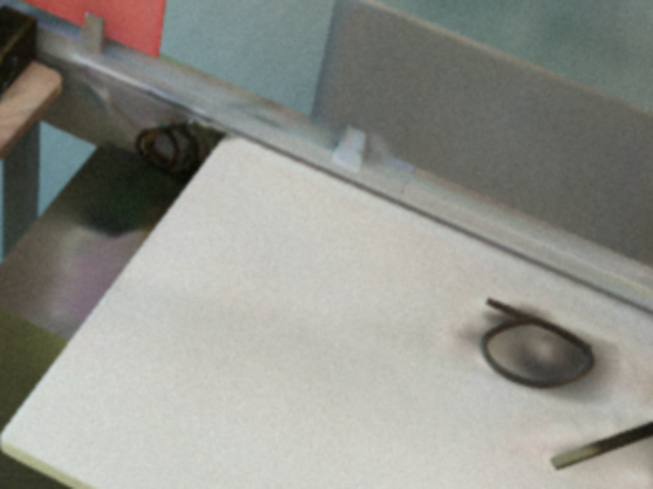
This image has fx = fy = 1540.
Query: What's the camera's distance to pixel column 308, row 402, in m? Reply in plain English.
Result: From the lens, pixel column 308, row 402 is about 2.41 m away.
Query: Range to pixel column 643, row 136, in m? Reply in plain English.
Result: As far as I can tell, pixel column 643, row 136 is 2.45 m from the camera.
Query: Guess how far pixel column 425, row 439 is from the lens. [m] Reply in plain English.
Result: The depth of pixel column 425, row 439 is 2.40 m.
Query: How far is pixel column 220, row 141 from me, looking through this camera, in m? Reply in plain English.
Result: Pixel column 220, row 141 has a depth from the camera of 2.79 m.
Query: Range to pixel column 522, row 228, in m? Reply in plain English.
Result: In this image, the depth of pixel column 522, row 228 is roughly 2.67 m.
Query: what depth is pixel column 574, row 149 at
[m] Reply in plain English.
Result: The camera sees pixel column 574, row 149 at a depth of 2.52 m.
